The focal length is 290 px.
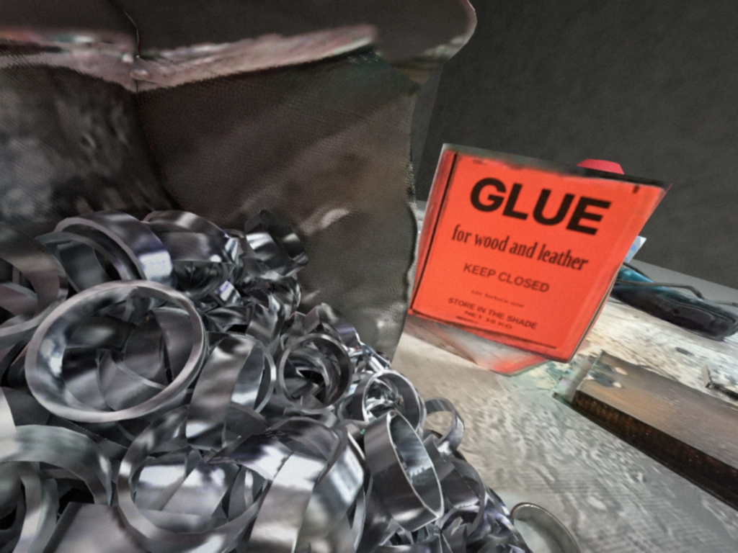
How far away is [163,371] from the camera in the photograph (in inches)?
4.05

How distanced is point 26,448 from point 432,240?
34.5 centimetres

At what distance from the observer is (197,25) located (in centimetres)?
15.2

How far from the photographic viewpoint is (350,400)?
0.191m

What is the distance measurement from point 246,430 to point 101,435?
0.045m

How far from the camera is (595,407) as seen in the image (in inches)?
10.99

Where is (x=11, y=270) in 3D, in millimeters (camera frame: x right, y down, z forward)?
(-138, -2, 111)

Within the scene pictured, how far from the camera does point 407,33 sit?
0.502 feet

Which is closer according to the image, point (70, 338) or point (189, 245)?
point (70, 338)

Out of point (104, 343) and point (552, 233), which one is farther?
point (552, 233)

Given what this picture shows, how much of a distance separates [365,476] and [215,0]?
22.8 centimetres

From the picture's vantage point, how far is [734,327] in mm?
538

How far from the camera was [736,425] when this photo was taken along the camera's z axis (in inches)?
10.44

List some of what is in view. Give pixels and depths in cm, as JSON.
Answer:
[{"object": "brownish rectangular plate", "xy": [698, 438], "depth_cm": 24.4}, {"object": "red adhesive can", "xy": [512, 215], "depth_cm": 32.8}]

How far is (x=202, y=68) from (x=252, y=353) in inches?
6.61

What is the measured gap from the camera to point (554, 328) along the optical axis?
1.162 feet

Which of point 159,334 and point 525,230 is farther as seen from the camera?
point 525,230

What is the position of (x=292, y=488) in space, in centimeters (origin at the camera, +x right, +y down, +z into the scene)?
(-2.3, 6.3, 8.6)
